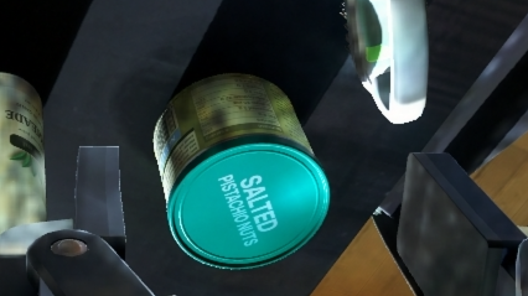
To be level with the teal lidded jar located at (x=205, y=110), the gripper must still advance 28.8 centimeters.
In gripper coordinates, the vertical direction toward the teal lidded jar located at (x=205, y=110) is down.
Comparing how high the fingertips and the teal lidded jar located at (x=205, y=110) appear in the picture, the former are lower.
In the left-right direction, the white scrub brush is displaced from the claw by 10.8 centimeters to the right.
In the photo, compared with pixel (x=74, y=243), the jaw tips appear higher.
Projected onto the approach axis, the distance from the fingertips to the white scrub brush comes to 24.3 centimeters.
